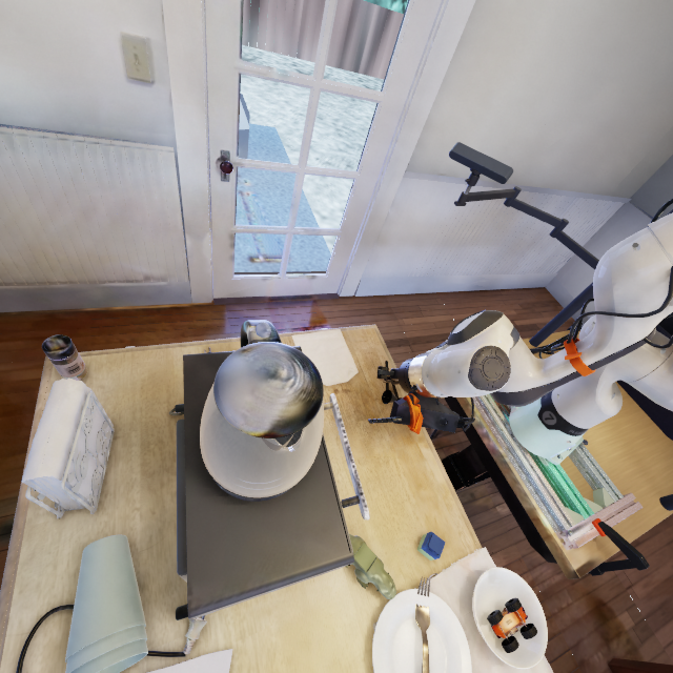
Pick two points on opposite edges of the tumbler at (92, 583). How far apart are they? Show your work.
Real size ≈ 12.9 cm
Edges: (85, 546), (104, 637)
Size in the image = sqrt((104 - 85)^2 + (637 - 546)^2) = 93 px
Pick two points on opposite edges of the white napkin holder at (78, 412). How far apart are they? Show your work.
Real size ≈ 20.9 cm
Edges: (54, 515), (84, 383)
Size in the image = sqrt((84 - 54)^2 + (515 - 383)^2) = 135 px
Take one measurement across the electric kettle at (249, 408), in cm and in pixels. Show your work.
Real size ≈ 13.6 cm
Edges: (209, 392), (321, 437)
Size in the image = sqrt((321 - 209)^2 + (437 - 392)^2) = 121 px
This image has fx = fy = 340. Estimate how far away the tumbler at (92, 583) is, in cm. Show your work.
Distance = focal length * real size / size in the image = 340 * 12.9 / 93 = 47.2 cm
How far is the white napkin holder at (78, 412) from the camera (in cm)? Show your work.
Distance = focal length * real size / size in the image = 340 * 20.9 / 135 = 52.6 cm
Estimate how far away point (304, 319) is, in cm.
218.4
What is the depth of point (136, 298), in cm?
185.5
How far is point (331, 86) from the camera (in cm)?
136.3
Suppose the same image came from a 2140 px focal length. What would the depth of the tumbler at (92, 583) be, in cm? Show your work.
Distance = focal length * real size / size in the image = 2140 * 12.9 / 93 = 296.8 cm
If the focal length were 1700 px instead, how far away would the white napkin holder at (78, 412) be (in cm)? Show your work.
Distance = focal length * real size / size in the image = 1700 * 20.9 / 135 = 263.2 cm
